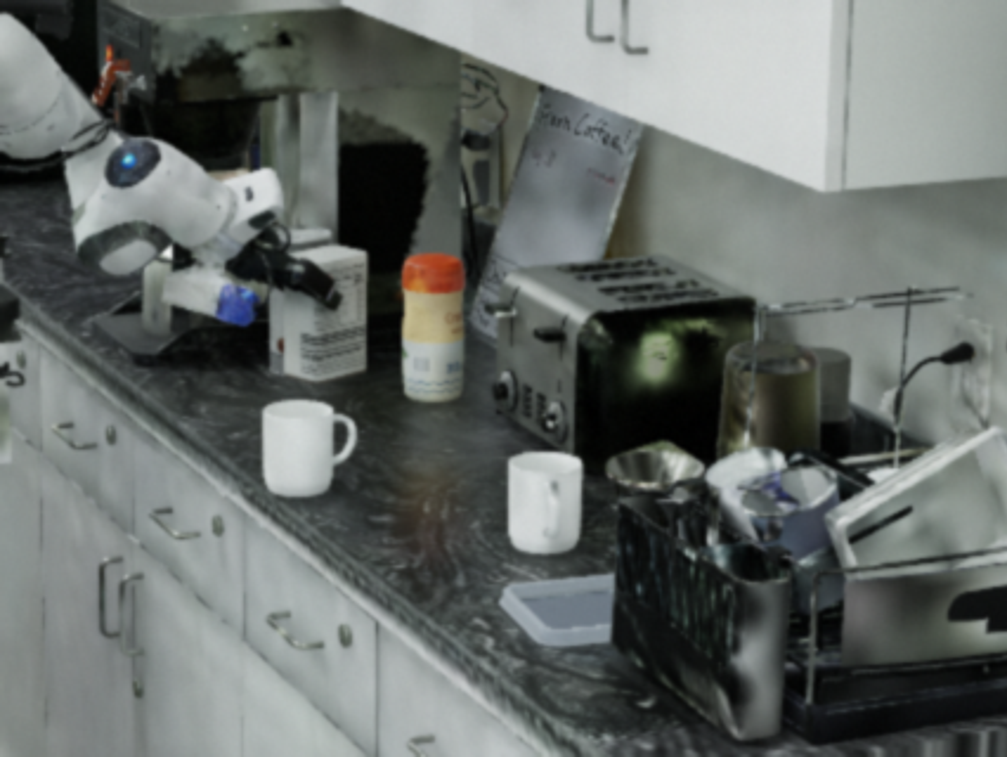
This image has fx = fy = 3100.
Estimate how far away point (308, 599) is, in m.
3.384
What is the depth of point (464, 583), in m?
3.161
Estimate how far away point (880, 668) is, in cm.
276.4
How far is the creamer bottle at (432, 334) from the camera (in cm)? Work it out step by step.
Actual span ≈ 13.6 cm
Edge pixels: (432, 293), (432, 401)
Span in pixels = 401 − 293 = 108 px
Distance = focal length × actual span / span in pixels = 3100 × 13.6 / 108 = 390.4 cm
